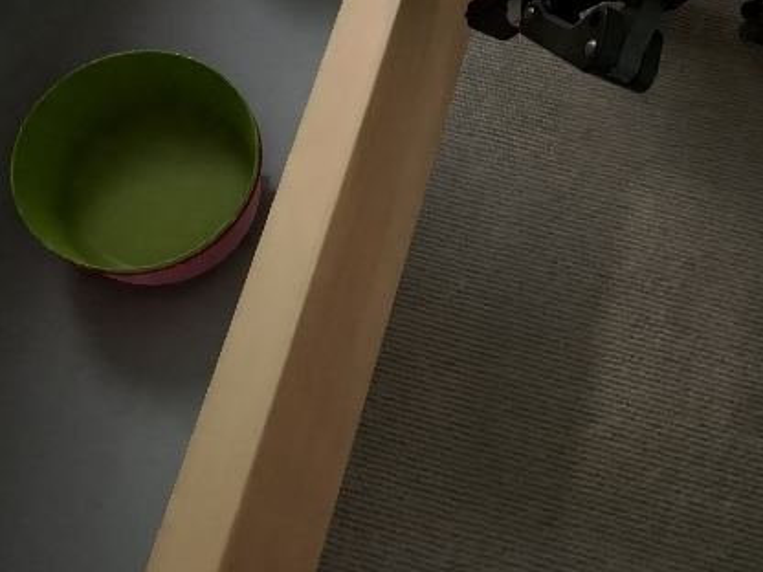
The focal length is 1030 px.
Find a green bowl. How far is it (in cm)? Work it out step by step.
Position in the image: (142, 198)
Edge pixels: (11, 161), (258, 161)
Size in pixels = 258 - 11 = 247 px
Actual size ≈ 11.9 cm
Depth = focal length · actual size / size in pixels = 1030 · 11.9 / 247 = 49.6 cm
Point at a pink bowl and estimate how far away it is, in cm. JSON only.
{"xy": [246, 219], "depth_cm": 51.9}
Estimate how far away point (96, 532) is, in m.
0.49
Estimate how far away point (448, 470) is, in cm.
103.4
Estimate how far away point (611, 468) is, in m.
1.04
